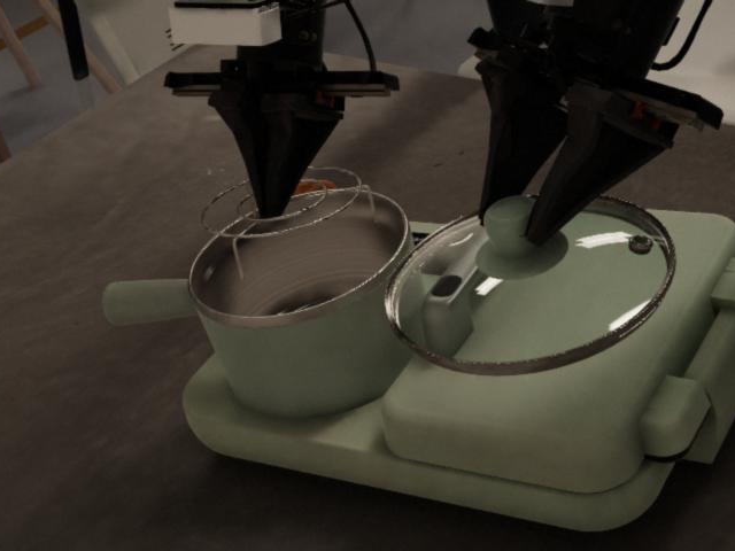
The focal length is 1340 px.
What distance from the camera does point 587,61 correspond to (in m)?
0.679

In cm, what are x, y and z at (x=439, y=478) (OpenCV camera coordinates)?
(4.5, 12.6, 83.5)

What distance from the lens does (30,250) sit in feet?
4.423

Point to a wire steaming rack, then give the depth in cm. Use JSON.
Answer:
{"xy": [308, 181], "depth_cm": 92.4}

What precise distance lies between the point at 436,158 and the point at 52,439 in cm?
45.6

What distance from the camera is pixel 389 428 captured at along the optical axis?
83.8cm

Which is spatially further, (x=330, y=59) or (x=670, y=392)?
(x=330, y=59)

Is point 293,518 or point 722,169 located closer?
point 293,518

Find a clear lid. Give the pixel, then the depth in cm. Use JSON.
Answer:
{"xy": [557, 288], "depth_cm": 68.3}

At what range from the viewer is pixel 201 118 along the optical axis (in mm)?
1511

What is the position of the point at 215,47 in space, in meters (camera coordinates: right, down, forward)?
(-0.191, -0.286, 1.683)

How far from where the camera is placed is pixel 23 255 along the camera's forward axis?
134.4 cm

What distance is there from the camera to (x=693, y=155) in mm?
1170

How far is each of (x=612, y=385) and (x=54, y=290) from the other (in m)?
0.643

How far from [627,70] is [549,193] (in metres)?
0.072

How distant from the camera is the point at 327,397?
0.895 m

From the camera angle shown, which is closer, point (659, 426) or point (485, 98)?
point (659, 426)

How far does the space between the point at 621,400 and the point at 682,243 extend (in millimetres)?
162

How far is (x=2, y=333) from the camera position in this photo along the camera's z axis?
122.4 cm
